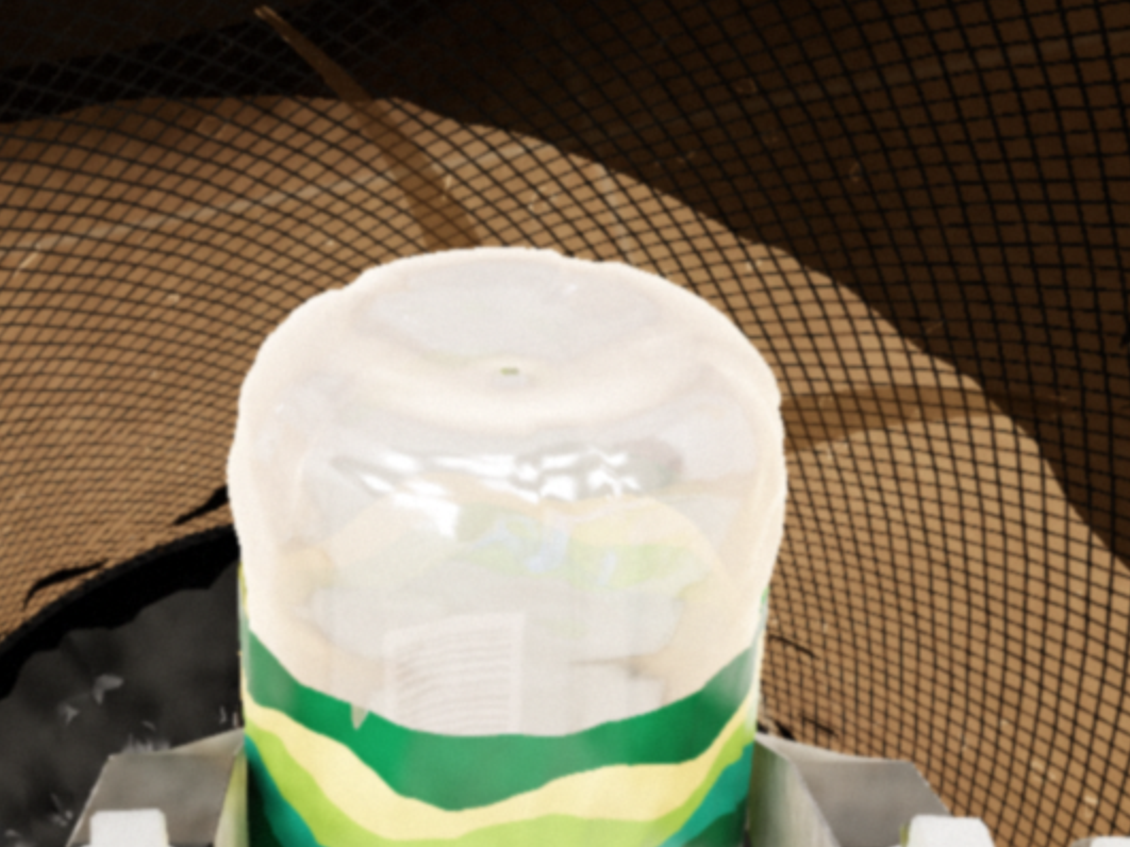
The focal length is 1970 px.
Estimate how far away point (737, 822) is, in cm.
20.4
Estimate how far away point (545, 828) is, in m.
0.183
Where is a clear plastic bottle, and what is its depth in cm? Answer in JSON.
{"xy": [569, 467], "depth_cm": 17.1}
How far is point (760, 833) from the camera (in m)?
0.209
